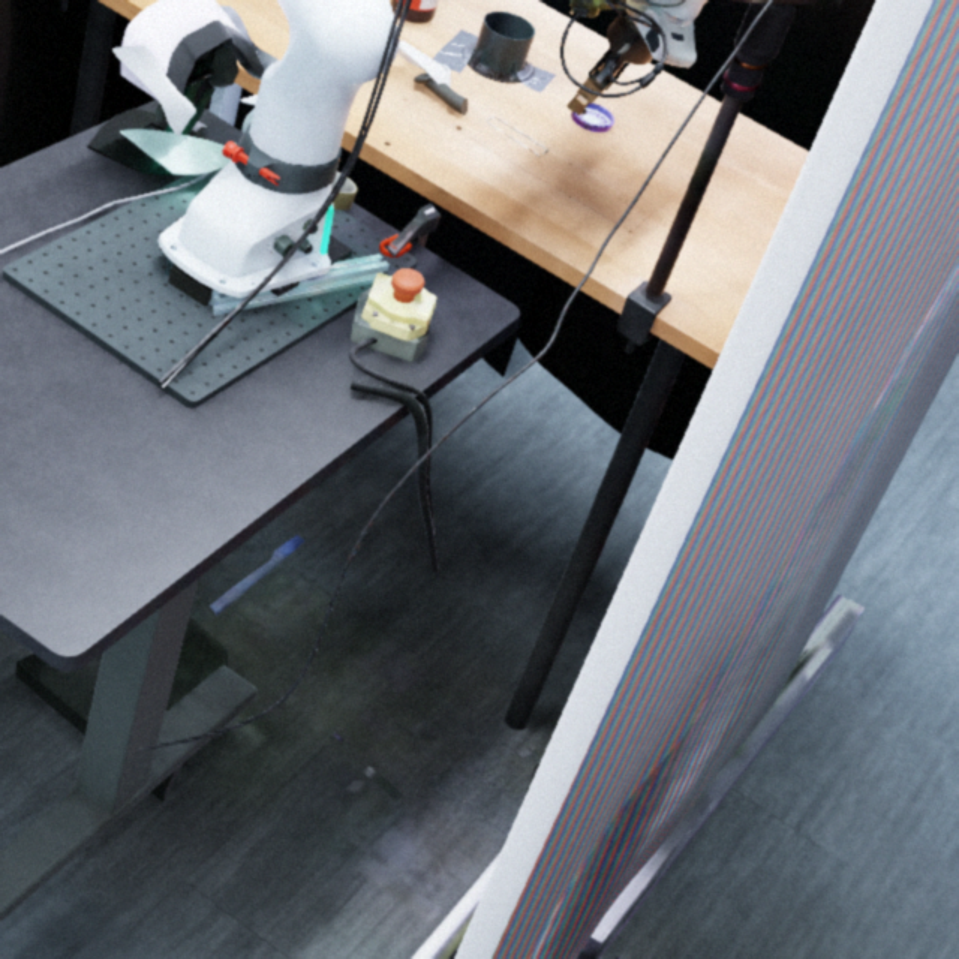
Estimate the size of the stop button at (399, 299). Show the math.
Actual size ≈ 10.7 cm
Edge pixels: (382, 351), (410, 268)
Size in pixels = √((410 - 382)² + (351 - 268)²) = 88 px
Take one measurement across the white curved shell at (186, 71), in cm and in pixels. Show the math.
Actual size ≈ 20.8 cm
Edge pixels: (147, 154), (218, 6)
Size in pixels = √((218 - 147)² + (154 - 6)²) = 164 px
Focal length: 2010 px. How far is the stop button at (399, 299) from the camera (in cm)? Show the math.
Depth = focal length × actual size / size in pixels = 2010 × 10.7 / 88 = 244.4 cm
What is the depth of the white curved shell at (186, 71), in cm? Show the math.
Depth = focal length × actual size / size in pixels = 2010 × 20.8 / 164 = 254.9 cm
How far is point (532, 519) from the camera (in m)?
3.62
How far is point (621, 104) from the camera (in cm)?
305.3
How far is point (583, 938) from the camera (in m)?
2.53
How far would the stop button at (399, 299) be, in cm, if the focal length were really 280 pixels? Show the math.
Depth = focal length × actual size / size in pixels = 280 × 10.7 / 88 = 34.0 cm
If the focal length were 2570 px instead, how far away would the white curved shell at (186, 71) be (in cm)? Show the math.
Depth = focal length × actual size / size in pixels = 2570 × 20.8 / 164 = 326.0 cm
